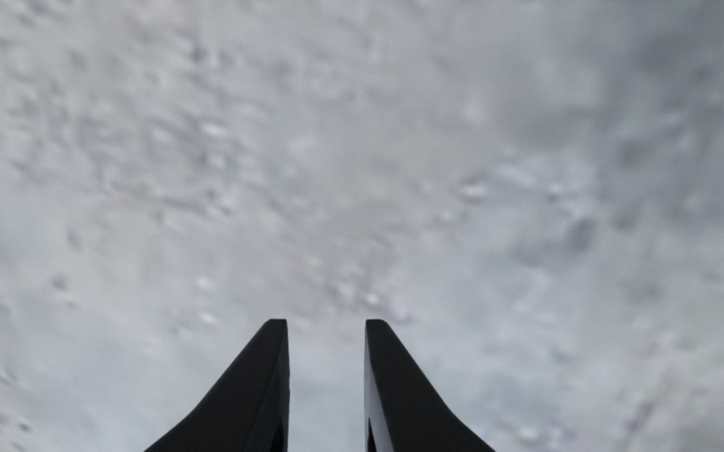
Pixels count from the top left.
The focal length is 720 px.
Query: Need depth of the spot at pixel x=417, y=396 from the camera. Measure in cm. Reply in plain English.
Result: Close to 8.3 centimetres.
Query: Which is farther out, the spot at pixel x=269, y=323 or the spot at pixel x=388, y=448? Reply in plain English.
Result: I'd go with the spot at pixel x=269, y=323.
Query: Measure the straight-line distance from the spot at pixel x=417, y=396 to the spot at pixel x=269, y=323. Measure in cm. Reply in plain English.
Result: Best guess: 3.2 centimetres.
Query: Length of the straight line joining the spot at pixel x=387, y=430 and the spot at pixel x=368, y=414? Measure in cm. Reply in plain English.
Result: They're about 2.6 centimetres apart.
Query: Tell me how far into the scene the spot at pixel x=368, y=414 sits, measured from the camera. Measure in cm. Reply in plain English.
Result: 10.2 centimetres or so.
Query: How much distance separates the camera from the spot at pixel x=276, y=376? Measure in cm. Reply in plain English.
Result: The camera is 9.3 centimetres from the spot at pixel x=276, y=376.
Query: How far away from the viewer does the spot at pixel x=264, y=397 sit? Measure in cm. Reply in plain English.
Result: 8.3 centimetres, roughly.
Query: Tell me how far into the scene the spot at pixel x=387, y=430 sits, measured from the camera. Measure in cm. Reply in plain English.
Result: 7.6 centimetres, roughly.
